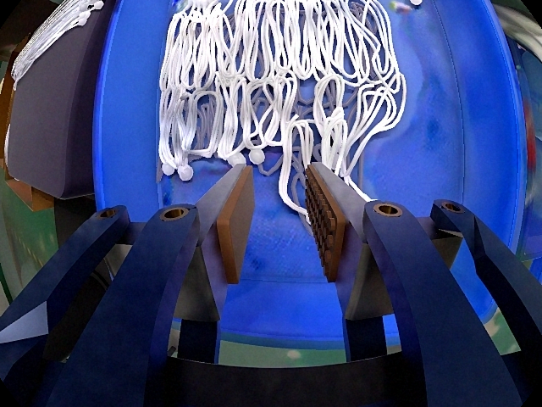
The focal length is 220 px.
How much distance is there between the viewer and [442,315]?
0.016 metres

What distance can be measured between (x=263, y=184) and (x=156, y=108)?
16.5 cm

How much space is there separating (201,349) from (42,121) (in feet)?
1.474

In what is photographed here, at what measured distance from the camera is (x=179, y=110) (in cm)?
21.9

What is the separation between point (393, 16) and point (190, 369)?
0.318 metres

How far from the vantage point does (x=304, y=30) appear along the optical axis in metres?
0.180

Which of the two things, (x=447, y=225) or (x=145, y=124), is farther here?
(x=145, y=124)

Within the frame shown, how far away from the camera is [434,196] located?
19.7 centimetres

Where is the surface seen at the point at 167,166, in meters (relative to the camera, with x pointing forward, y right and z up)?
(0.230, -0.117, 0.042)

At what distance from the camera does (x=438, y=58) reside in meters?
0.167

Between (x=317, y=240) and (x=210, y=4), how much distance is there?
29.1cm

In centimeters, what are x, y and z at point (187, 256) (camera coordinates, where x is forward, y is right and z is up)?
(3.2, -1.3, -0.8)

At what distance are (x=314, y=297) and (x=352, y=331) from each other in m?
0.180

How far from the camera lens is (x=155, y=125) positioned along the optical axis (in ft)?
0.764

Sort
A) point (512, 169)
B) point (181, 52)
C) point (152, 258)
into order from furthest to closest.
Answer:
point (181, 52)
point (512, 169)
point (152, 258)

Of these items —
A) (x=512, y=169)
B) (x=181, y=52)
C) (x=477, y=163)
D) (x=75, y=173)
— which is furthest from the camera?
(x=75, y=173)

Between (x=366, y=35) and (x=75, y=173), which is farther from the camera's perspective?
(x=75, y=173)

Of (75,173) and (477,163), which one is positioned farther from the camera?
(75,173)

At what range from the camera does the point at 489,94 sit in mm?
123

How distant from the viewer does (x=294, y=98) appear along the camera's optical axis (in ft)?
0.655

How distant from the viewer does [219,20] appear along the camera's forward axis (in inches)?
7.49

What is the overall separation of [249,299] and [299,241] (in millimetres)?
80

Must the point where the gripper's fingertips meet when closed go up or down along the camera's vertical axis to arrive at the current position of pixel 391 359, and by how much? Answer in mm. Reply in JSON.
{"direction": "down", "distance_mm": 24}

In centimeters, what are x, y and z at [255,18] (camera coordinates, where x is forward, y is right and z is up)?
(18.8, -1.8, 20.7)

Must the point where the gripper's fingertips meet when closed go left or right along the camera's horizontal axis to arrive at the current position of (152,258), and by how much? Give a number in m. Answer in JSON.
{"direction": "left", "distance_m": 0.020}

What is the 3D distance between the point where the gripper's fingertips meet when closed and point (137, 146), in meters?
0.196

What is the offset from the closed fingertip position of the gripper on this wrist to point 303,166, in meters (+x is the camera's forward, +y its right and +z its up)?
(0.117, 0.029, 0.029)
